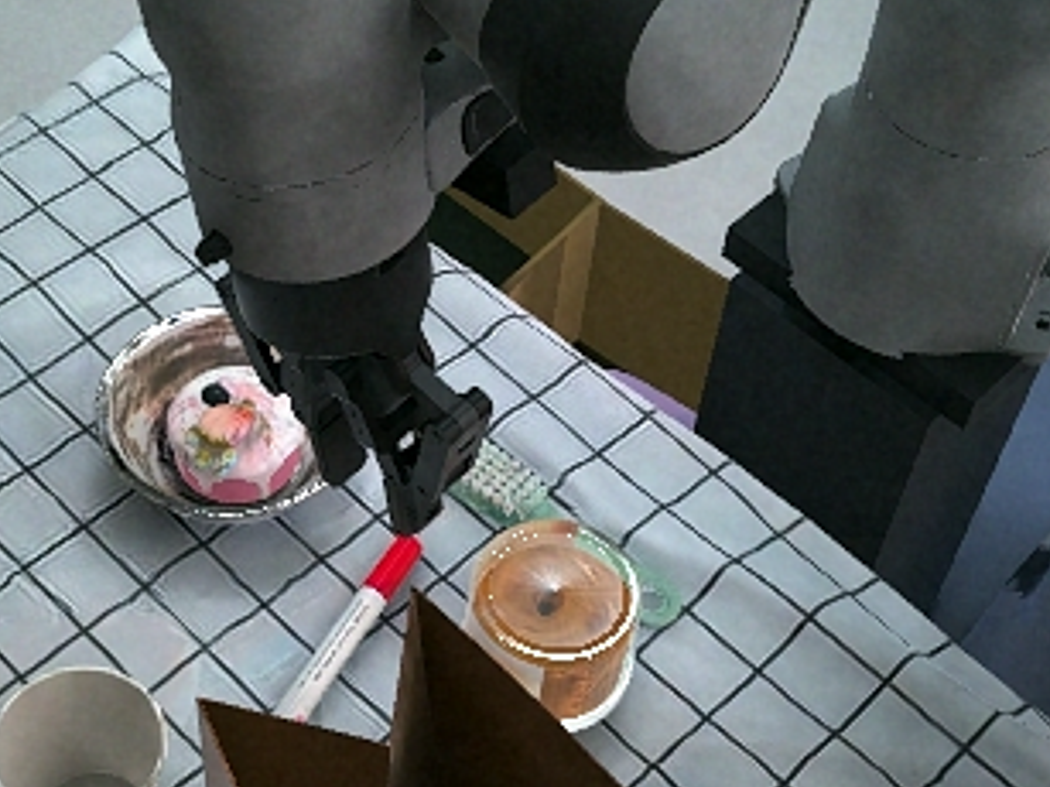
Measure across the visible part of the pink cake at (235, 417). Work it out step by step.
Real size ≈ 7.0 cm
Opposite edges: (235, 366), (235, 502)
Size in pixels = 502 - 366 = 136 px
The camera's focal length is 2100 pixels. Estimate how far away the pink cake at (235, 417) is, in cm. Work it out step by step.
Depth = focal length × real size / size in pixels = 2100 × 7.0 / 136 = 108.1 cm
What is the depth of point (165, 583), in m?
1.049
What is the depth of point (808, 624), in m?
1.038
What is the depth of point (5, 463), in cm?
109.0
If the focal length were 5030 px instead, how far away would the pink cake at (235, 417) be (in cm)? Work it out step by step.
Depth = focal length × real size / size in pixels = 5030 × 7.0 / 136 = 258.9 cm
